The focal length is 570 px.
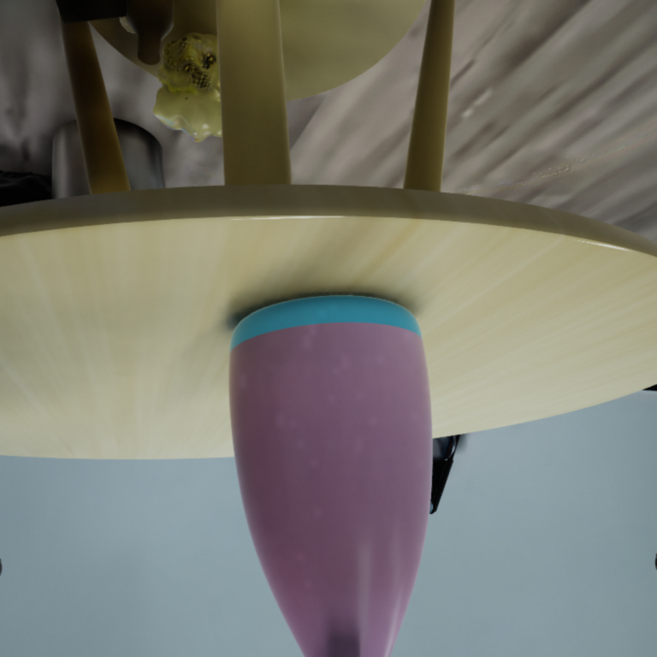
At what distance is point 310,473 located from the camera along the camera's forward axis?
0.614 ft

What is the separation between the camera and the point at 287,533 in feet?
0.619

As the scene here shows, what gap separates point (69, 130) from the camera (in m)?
1.150

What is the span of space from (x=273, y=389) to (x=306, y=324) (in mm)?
25

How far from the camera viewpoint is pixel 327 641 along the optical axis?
188 millimetres

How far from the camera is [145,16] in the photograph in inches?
20.24

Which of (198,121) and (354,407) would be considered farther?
(198,121)

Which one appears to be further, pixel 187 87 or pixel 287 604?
pixel 187 87

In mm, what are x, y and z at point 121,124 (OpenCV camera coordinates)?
(-421, -416, 1159)

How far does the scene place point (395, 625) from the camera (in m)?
0.195

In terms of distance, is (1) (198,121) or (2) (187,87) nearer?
(2) (187,87)

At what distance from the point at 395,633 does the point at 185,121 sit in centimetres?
66.0

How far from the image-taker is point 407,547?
19.4cm

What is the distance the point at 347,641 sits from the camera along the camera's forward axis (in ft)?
0.613

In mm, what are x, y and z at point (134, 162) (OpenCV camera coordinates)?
(-390, -335, 1144)

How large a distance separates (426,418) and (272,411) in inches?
2.27

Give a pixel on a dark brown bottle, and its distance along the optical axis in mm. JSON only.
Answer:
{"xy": [150, 29], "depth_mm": 516}

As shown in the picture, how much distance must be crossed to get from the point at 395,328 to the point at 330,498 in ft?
0.211
